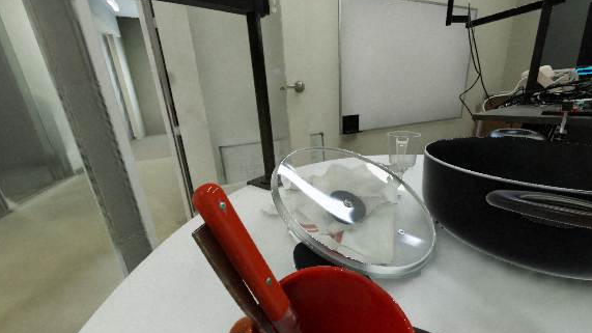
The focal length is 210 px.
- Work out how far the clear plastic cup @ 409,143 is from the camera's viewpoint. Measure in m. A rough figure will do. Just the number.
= 0.52
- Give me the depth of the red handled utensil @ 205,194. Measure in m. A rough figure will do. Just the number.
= 0.12
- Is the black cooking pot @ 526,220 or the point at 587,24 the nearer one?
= black cooking pot @ 526,220
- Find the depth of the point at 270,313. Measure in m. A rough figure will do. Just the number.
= 0.12
